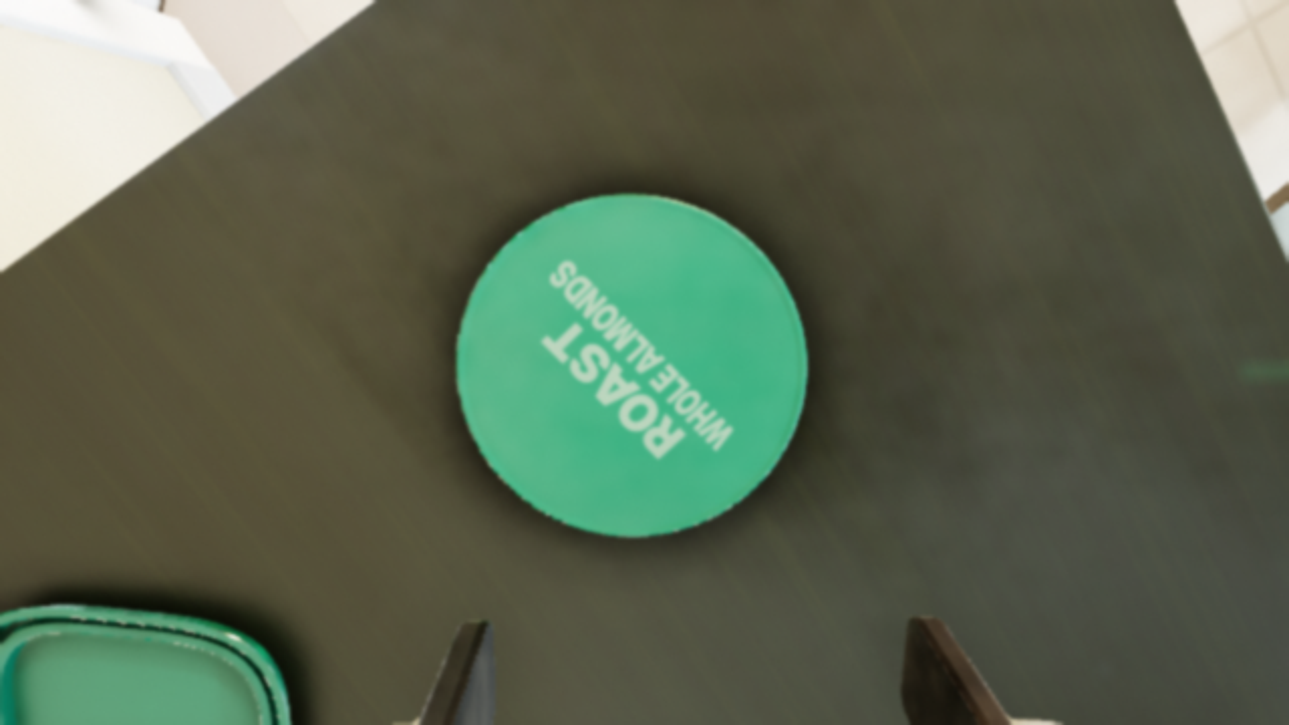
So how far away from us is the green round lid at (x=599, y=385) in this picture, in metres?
0.188 m
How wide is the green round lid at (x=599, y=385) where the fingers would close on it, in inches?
3.5 in
